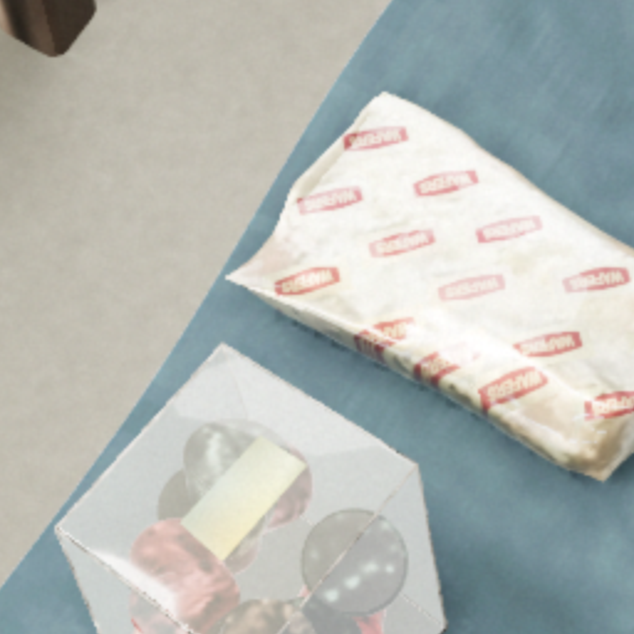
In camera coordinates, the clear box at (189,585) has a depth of 0.86 m.
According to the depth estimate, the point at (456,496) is 1.00 m from the camera.
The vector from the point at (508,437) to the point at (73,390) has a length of 0.89 m.
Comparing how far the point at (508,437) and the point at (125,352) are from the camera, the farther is the point at (125,352).
